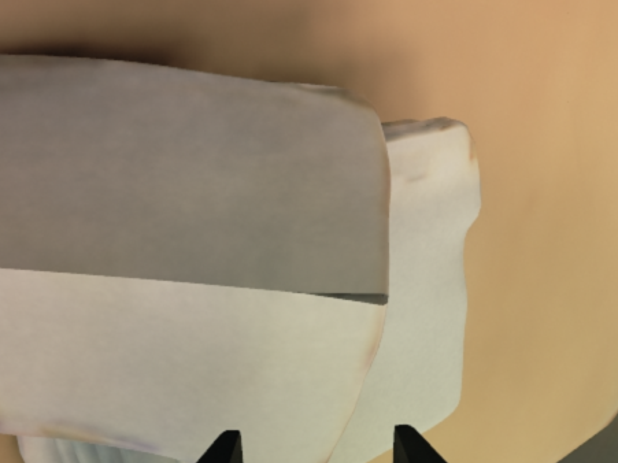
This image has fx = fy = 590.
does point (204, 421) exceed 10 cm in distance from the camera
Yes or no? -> yes
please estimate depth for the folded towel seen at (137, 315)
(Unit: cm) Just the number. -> 17.6
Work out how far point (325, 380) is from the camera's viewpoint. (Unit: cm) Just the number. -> 18.2
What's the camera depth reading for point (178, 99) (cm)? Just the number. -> 18.8
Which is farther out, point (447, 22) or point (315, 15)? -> point (447, 22)
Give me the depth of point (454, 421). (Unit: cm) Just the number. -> 47.9
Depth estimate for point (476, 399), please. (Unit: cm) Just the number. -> 48.6
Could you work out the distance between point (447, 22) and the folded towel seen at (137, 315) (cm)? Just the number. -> 22.3
